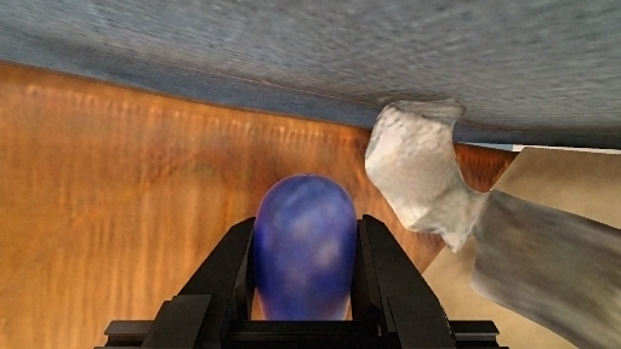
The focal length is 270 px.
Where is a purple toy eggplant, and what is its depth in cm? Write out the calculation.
Pixel: (307, 276)
Edges: (253, 246), (355, 246)
Span in the image = 355 − 253 = 102 px
Actual span ≈ 3.4 cm
Distance = focal length × actual span / span in the image = 270 × 3.4 / 102 = 9.0 cm
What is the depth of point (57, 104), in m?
0.097
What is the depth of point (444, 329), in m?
0.061
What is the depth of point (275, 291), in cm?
8.8
